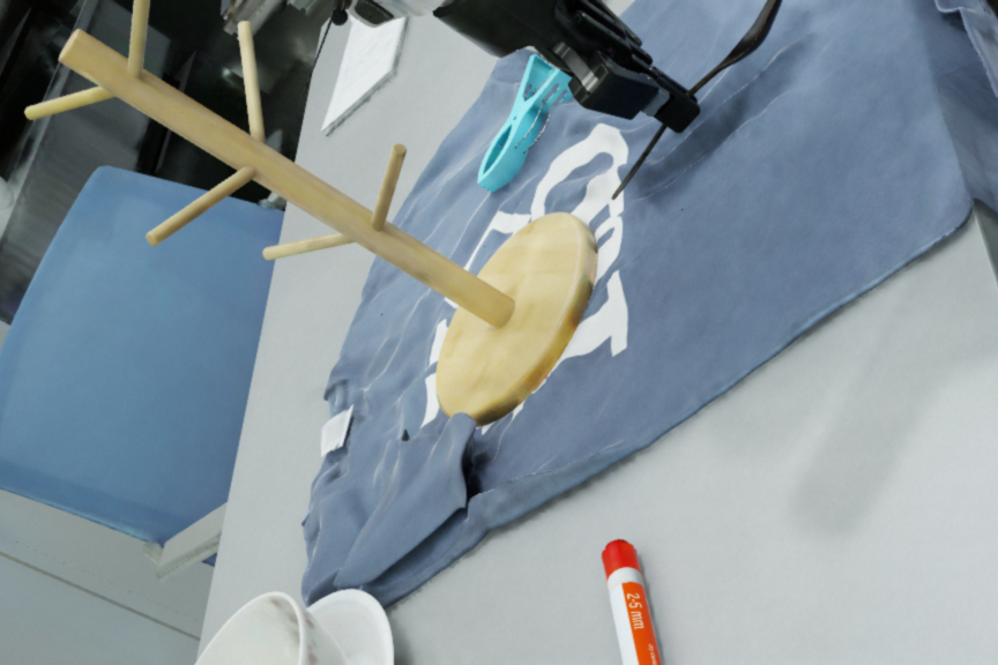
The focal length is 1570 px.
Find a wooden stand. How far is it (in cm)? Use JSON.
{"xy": [509, 311], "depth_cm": 107.1}
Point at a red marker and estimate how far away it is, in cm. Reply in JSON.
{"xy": [630, 584], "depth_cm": 80.4}
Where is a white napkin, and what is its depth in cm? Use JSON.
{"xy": [362, 74], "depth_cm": 168.2}
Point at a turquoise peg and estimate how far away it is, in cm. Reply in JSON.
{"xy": [531, 116], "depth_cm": 121.5}
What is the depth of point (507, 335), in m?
1.062
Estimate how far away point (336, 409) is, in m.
1.245
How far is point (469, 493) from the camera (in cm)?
101.0
